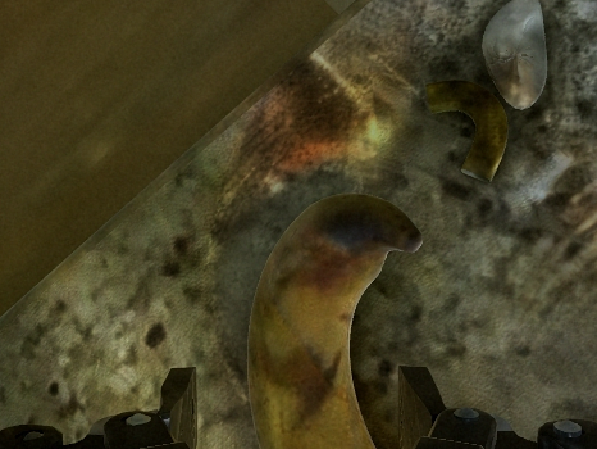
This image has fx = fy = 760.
[request] Could you work out the distance between the banana at (310, 423) and pixel (273, 209)?
A) 4 inches
B) 2 inches
[reply] A
[request] Estimate the camera's range to pixel (168, 341).
A) 4 inches
B) 7 inches
C) 11 inches
D) 19 inches
[reply] C
[request] Can you tell how far the banana at (310, 423) is from the camera?
A) 16 inches
B) 9 inches
[reply] B
[request] Depth reading at pixel (481, 127)?
A) 10 inches
B) 18 inches
[reply] A
[request] does pixel (417, 122) sit further than 20 inches away from the lens
A) Yes
B) No
[reply] B
[request] Estimate how far pixel (466, 393) lies from pixel (417, 122) in the physical scene.
A) 4 inches
B) 2 inches
C) 3 inches
D) 1 inch
[reply] A
